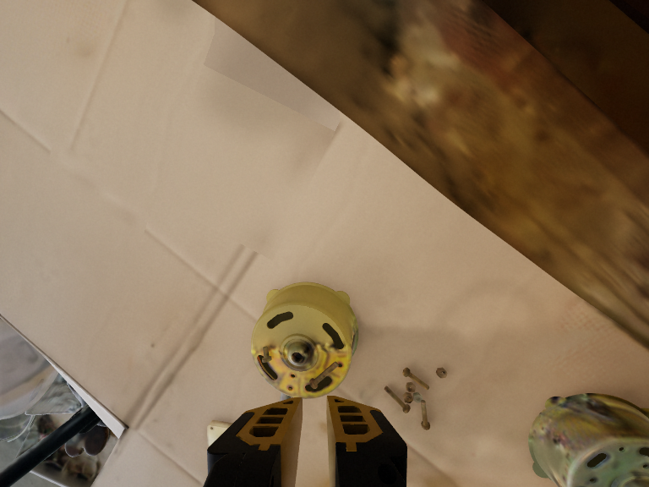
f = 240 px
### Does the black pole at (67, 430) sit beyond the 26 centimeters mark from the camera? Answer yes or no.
yes

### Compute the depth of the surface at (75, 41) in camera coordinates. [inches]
7.8 inches

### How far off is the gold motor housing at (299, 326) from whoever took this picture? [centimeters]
16.8 centimeters

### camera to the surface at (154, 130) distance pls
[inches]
7.8 inches

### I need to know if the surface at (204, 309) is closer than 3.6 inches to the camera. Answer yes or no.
no

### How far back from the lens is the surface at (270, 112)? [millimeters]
182 millimeters

